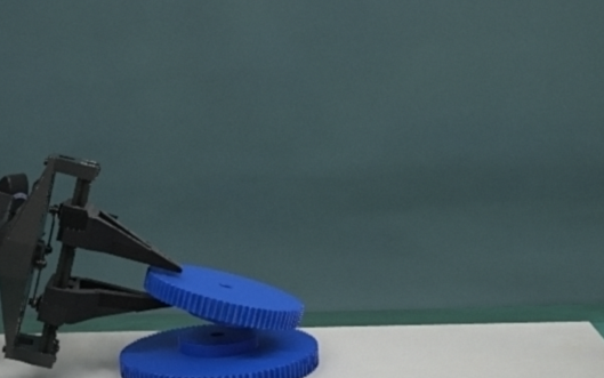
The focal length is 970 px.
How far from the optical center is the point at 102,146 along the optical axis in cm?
98.6

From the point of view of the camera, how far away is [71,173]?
26.72 inches

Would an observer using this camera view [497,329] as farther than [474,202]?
No

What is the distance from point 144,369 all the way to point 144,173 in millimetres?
336

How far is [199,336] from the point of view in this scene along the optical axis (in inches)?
28.68

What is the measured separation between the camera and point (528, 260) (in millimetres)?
957

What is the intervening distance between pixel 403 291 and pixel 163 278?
0.330 metres

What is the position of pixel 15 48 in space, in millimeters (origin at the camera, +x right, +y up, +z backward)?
(-299, 147, -995)

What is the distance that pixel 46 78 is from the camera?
0.991 meters

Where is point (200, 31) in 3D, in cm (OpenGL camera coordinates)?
(-10.2, 15.8, -96.9)

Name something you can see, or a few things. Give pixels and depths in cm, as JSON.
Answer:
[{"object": "large blue gear", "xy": [191, 371], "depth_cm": 67.4}, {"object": "small blue gear", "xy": [187, 291], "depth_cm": 67.3}]

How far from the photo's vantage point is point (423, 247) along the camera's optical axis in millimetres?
965

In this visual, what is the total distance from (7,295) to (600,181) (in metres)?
0.572

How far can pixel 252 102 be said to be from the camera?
96.6 cm

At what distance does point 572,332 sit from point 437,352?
0.117 m

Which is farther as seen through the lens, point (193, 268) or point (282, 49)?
point (282, 49)

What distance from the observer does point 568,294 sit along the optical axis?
94.9cm
